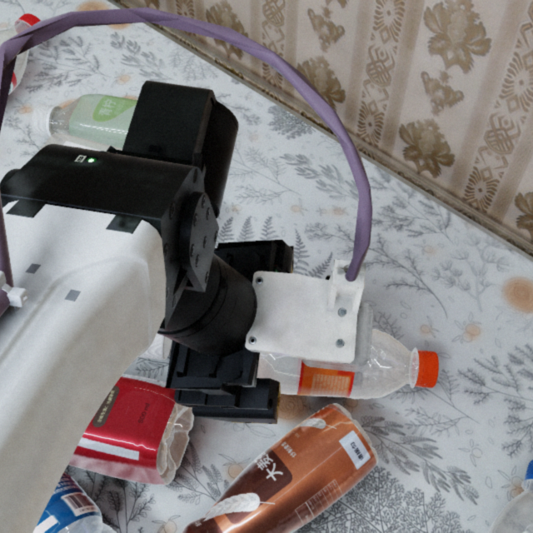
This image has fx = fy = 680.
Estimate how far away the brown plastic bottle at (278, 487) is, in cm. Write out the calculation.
Actual size ≈ 5.6 cm
Edges: (255, 458), (307, 523)
Size in pixels = √((307 − 255)² + (523 − 458)²) = 83 px
Depth = focal length × actual size ÷ size in pixels = 680 × 5.6 ÷ 83 = 45.9 cm
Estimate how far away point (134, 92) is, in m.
0.745
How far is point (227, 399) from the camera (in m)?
0.439
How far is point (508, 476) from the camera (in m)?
0.525
